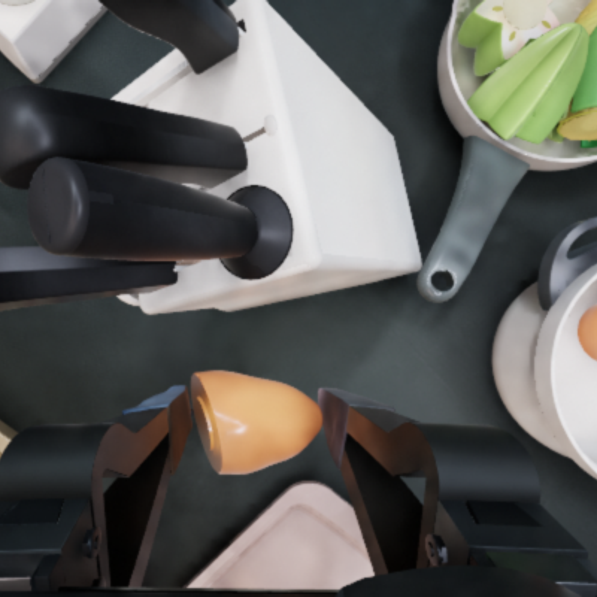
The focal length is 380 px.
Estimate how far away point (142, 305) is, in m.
0.12
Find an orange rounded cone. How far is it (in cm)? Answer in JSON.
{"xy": [249, 423], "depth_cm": 12.3}
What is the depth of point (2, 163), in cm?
5.8
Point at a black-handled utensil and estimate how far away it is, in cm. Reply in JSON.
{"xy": [88, 217], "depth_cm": 5.2}
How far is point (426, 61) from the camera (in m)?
0.23
